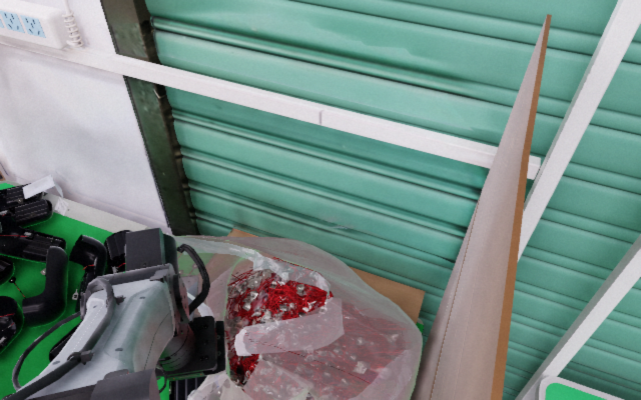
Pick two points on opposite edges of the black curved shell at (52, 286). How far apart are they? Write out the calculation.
Real span ≈ 12.6 cm
Opposite edges: (32, 327), (68, 257)
Span in pixels = √((68 - 32)² + (327 - 257)²) = 79 px
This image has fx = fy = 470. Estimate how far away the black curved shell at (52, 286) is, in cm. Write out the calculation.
Distance from the camera = focal length · real span / span in pixels = 470 · 12.6 / 79 = 75.0 cm
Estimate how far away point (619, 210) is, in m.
0.56
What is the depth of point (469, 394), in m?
0.22
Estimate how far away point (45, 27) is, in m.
0.65
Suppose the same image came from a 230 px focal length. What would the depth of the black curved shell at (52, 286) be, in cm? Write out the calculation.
Distance from the camera = focal length · real span / span in pixels = 230 · 12.6 / 79 = 36.7 cm
